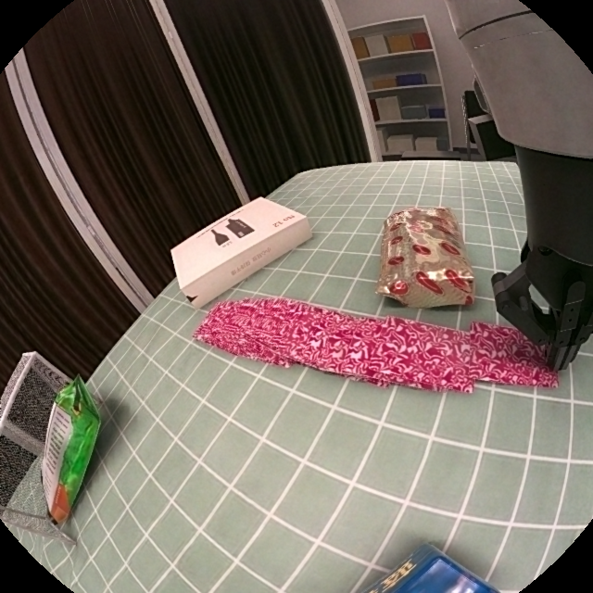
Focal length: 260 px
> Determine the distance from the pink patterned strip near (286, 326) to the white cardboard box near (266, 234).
153 mm
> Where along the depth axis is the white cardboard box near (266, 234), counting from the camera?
341 mm
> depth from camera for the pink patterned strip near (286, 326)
244 mm
